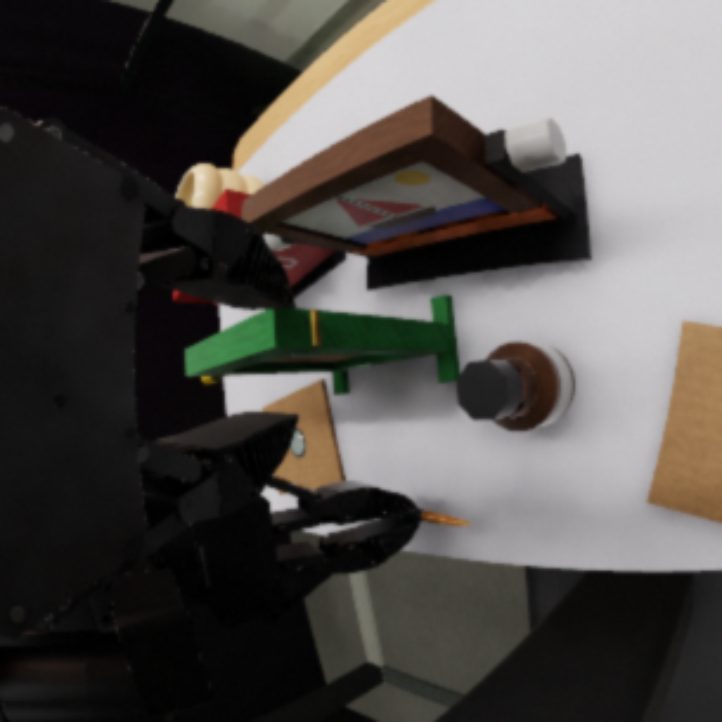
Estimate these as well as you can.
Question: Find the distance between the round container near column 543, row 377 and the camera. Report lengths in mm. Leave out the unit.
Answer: 215

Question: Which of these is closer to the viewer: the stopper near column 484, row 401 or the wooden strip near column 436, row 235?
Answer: stopper

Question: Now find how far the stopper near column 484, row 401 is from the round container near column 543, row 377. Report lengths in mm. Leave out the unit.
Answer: 39

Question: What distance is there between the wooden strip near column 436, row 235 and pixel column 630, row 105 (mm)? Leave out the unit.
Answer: 160

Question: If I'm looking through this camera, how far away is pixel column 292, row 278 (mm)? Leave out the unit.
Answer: 436

